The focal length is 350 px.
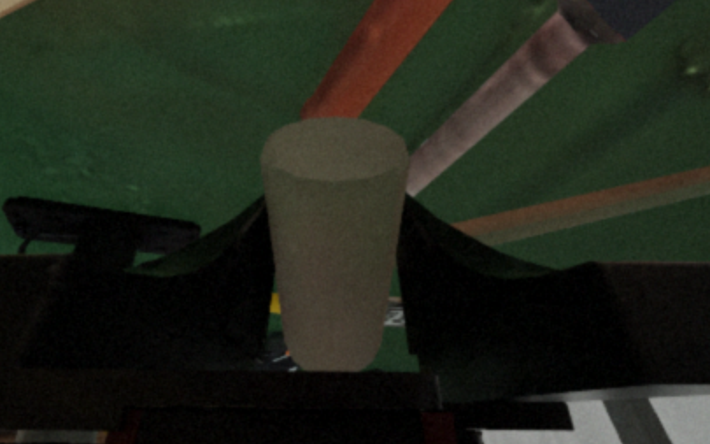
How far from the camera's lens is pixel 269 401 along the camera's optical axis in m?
0.030

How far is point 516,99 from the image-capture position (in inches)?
11.49

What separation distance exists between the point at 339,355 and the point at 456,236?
0.082 metres

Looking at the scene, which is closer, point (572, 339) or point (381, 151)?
point (572, 339)

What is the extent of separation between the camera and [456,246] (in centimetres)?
9.2

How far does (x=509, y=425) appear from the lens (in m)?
0.076

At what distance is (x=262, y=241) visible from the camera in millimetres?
117

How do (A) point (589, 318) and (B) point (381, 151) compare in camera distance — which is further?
(B) point (381, 151)

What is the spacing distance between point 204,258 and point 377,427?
63 mm

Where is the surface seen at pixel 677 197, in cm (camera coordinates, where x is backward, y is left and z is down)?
(-18.7, -15.7, -1.2)

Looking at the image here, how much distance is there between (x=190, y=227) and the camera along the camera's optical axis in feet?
1.357

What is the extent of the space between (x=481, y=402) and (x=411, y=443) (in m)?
0.057

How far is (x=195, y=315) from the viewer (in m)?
0.070

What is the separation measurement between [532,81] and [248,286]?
27.4cm

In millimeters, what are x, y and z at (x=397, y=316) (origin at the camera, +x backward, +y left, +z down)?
(-711, -78, 193)

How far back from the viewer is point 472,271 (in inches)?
2.84

